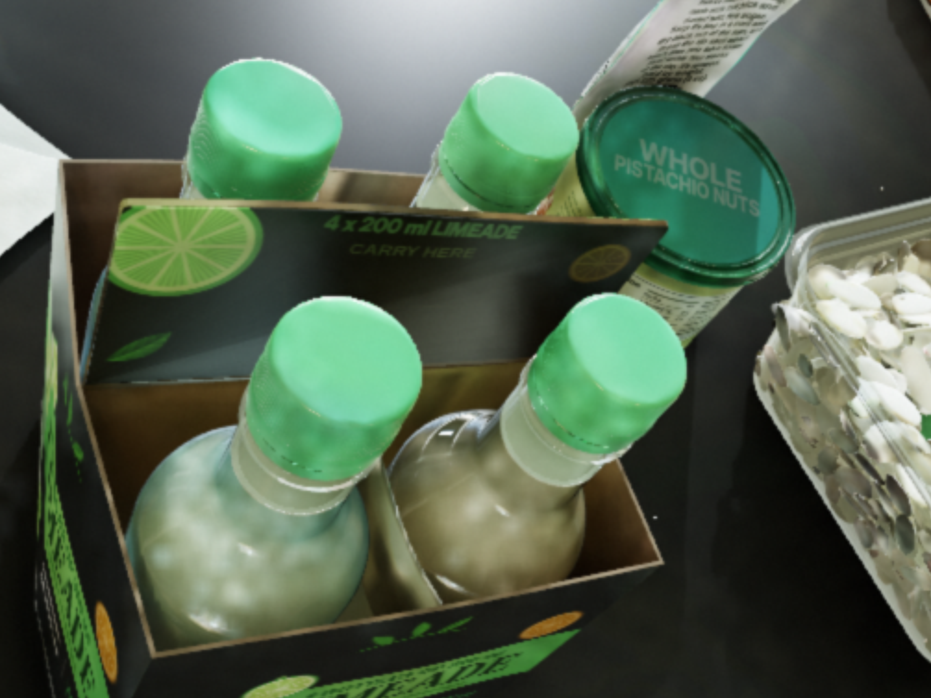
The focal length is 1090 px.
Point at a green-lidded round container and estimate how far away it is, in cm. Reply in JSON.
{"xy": [663, 154], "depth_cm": 40.1}
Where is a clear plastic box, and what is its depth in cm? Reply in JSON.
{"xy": [837, 378], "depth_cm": 39.6}
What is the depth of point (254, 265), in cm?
19.5
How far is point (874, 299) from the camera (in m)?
0.428
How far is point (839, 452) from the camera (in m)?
0.408
